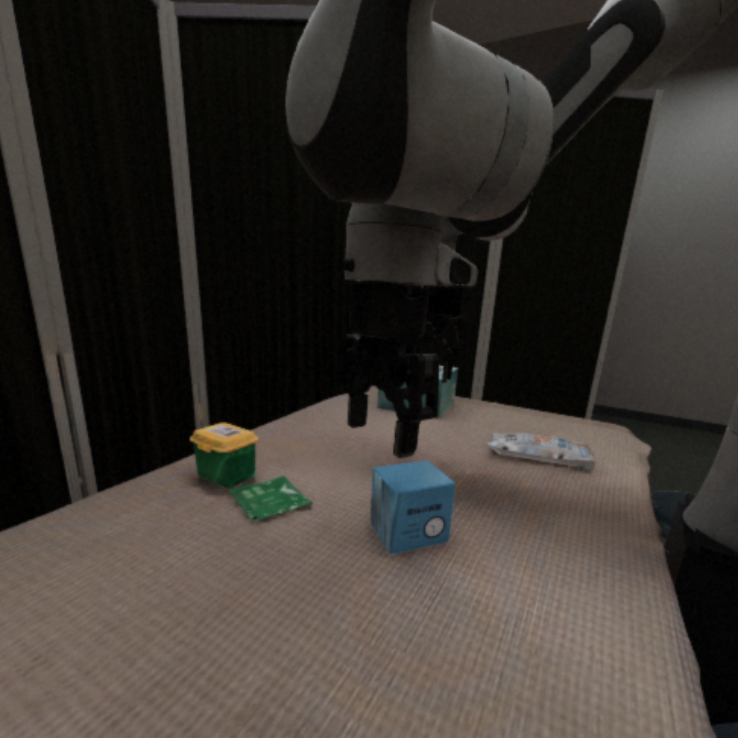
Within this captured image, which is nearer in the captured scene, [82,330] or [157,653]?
[157,653]

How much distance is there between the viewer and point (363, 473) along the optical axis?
2.154 feet

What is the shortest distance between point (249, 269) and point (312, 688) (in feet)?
4.19

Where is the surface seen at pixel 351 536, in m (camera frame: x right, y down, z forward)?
(-0.019, 0.217, 0.481)

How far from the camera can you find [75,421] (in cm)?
85.7

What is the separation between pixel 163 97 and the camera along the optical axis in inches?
50.08

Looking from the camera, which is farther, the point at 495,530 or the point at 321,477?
the point at 321,477

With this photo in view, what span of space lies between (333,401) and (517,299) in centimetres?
101.0

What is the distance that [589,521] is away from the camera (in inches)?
20.92

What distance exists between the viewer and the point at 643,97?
154.8cm

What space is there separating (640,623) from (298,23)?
1.56 meters

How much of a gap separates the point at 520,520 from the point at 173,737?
1.463 feet

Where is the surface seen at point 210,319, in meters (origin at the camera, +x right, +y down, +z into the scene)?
(-0.535, -0.145, 1.429)

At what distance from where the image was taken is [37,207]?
78.5cm

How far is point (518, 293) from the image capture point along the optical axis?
1681 millimetres

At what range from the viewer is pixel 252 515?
510 millimetres

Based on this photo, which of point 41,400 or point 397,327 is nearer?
point 397,327
